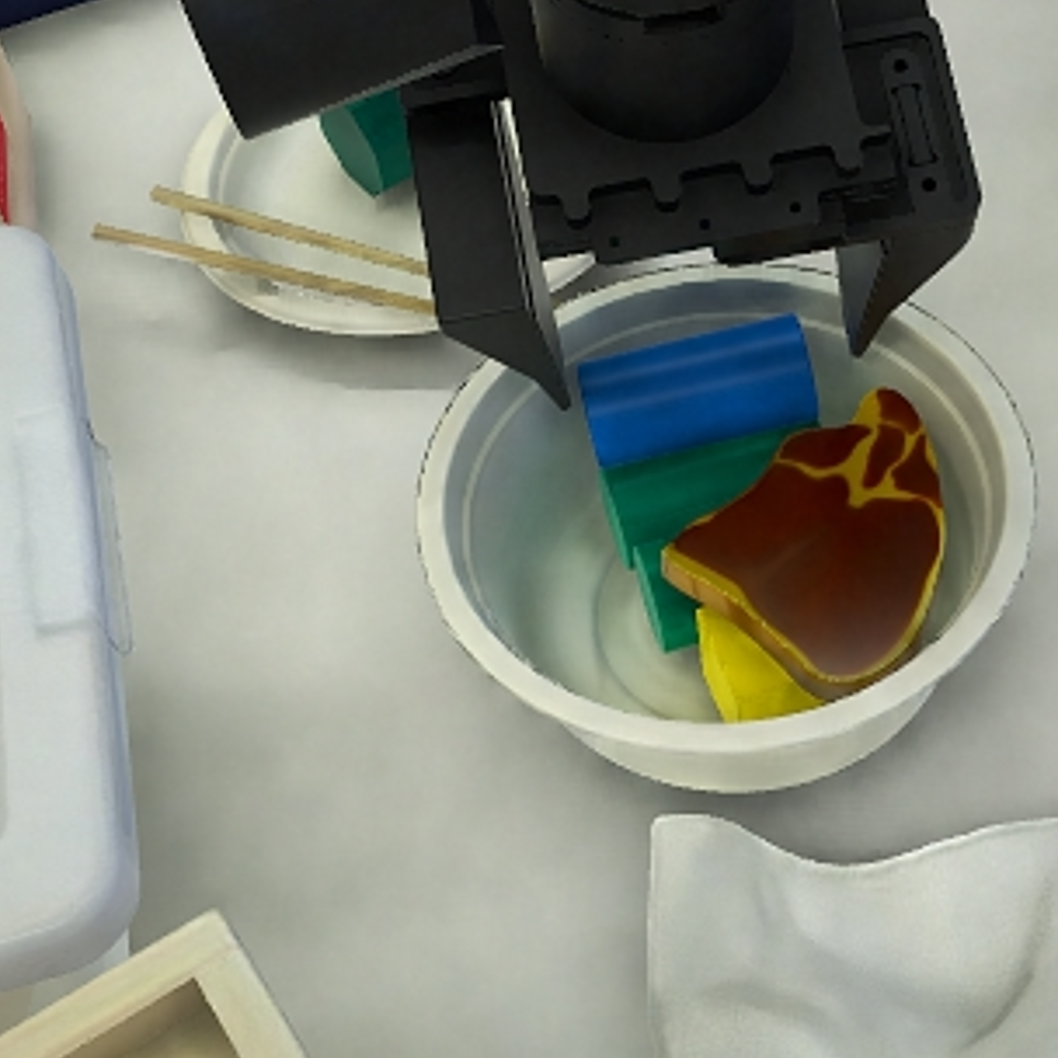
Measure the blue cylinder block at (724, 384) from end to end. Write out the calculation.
Actual size ≈ 6.0 cm
Edge pixels: (584, 417), (810, 365)
Apparent size = √((810 - 584)² + (417 - 365)²) = 232 px
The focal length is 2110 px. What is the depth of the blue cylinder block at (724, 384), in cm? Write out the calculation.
Distance = focal length × actual size / apparent size = 2110 × 6.0 / 232 = 54.6 cm
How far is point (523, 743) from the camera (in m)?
0.553
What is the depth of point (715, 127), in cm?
45.5
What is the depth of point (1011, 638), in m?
0.558
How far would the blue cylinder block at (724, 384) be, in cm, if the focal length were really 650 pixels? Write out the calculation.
Distance = focal length × actual size / apparent size = 650 × 6.0 / 232 = 16.8 cm
